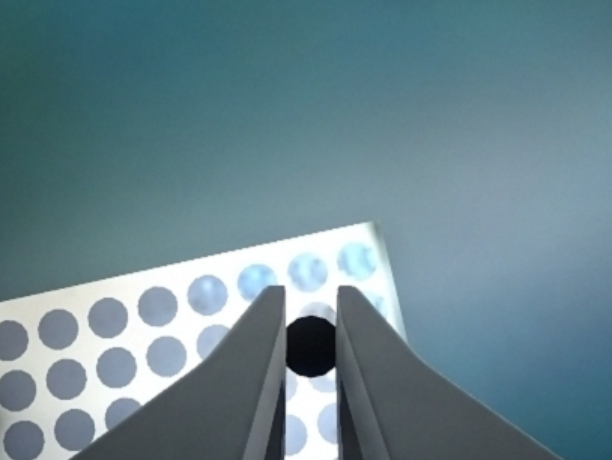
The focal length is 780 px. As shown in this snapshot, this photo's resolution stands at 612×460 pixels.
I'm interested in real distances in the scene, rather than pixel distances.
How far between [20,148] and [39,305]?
4.1cm

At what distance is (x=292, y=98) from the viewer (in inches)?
7.82

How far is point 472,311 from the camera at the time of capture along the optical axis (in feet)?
0.625

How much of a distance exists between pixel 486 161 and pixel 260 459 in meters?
0.133

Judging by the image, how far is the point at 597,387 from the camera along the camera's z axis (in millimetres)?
188

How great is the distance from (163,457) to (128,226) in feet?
0.450

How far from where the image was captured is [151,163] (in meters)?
0.197

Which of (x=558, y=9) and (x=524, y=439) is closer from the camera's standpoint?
(x=524, y=439)

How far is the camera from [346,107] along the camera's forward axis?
0.198 meters

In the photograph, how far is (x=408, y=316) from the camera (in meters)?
0.191

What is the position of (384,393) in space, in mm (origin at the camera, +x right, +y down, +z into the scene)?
(8, 16, 77)

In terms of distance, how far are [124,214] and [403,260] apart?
7.1 centimetres

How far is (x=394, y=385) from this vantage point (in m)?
0.079

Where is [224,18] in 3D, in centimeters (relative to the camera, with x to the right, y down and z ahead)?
(-2.1, -5.4, 20.2)

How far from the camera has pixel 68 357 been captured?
18.9 centimetres

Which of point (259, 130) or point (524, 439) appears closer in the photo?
point (524, 439)
